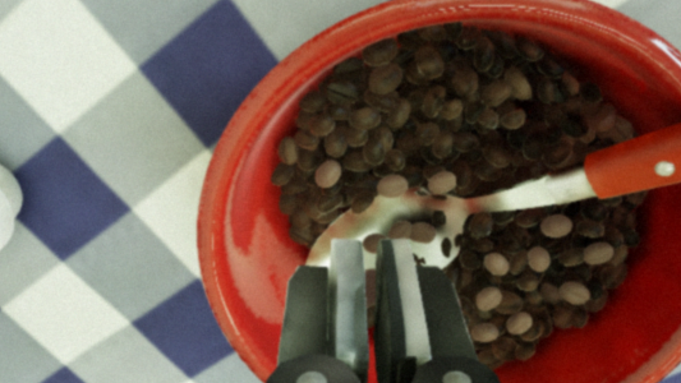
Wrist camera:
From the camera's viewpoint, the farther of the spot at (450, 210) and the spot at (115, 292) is the spot at (115, 292).
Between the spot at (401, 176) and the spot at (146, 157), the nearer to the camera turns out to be the spot at (401, 176).
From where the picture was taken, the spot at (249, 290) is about 206 mm away.
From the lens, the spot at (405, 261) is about 110 mm away.
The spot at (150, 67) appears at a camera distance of 218 mm.
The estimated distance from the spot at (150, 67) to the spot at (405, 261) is 147 mm.
